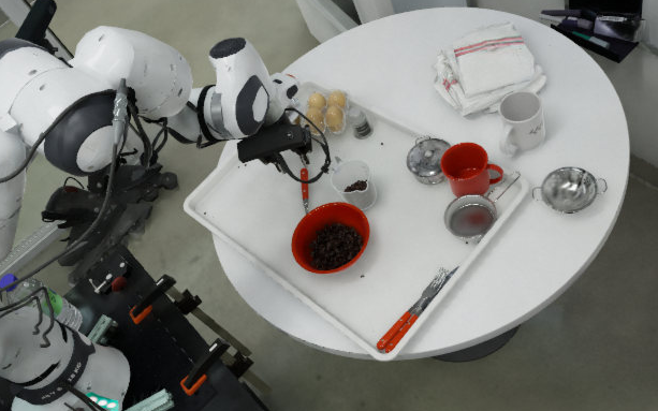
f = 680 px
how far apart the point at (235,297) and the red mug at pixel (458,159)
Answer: 1.17 metres
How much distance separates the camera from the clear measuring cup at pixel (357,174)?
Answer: 1.41 metres
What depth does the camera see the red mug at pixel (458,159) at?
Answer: 1.35 metres
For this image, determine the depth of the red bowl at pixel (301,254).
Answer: 1.35 metres
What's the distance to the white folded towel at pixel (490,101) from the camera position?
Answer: 1.41 metres
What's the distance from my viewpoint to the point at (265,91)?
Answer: 1.24 metres
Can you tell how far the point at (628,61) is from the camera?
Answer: 1.72 metres
